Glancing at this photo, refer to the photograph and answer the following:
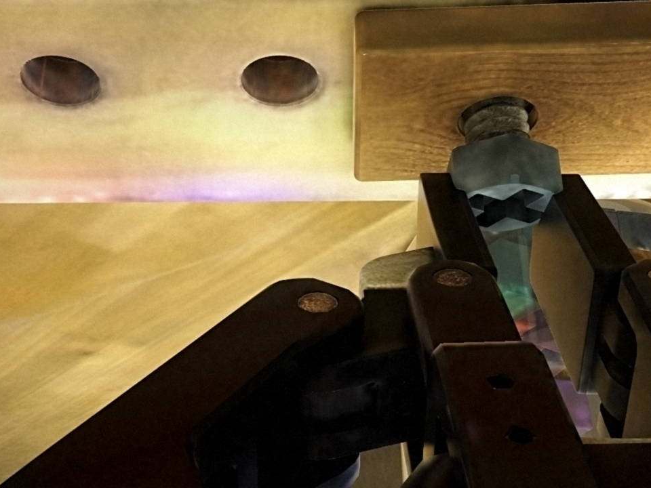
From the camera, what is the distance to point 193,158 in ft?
0.648

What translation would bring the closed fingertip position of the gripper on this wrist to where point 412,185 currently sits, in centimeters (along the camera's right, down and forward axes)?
(-1.2, -0.9, 3.3)

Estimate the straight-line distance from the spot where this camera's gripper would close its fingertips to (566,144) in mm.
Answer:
21

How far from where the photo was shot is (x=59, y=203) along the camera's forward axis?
17.49 inches

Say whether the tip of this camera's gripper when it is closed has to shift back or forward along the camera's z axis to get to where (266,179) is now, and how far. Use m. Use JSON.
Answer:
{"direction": "forward", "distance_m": 0.030}

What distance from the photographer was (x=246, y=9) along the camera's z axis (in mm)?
159

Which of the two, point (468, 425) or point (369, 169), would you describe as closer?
point (468, 425)

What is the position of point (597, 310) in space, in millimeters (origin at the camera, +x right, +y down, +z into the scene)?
(39, 10, 140)

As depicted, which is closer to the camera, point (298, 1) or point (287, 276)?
point (298, 1)

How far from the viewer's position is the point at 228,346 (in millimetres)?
114

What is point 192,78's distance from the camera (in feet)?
0.573

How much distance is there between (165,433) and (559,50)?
0.093 m

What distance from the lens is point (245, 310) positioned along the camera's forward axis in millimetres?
121

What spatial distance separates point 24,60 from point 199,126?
35 millimetres

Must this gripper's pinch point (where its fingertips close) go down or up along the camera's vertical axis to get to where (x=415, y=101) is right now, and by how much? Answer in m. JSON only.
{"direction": "up", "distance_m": 0.021}

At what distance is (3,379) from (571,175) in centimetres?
54.9

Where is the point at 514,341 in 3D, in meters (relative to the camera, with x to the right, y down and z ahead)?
(0.021, 0.011, 0.108)

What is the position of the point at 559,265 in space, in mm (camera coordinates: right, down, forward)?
(38, 3, 158)

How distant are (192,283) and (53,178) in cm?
31.9

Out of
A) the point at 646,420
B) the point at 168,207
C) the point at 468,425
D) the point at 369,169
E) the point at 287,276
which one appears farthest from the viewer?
the point at 287,276

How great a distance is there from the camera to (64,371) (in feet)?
2.066

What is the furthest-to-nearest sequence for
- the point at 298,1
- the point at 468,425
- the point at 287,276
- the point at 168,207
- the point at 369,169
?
the point at 287,276 → the point at 168,207 → the point at 369,169 → the point at 298,1 → the point at 468,425

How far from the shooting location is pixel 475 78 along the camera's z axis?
0.529 ft

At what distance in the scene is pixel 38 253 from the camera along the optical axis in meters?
0.486

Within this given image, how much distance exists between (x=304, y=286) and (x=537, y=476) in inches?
1.88

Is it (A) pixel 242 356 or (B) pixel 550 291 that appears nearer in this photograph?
(A) pixel 242 356

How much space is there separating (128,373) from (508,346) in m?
0.556
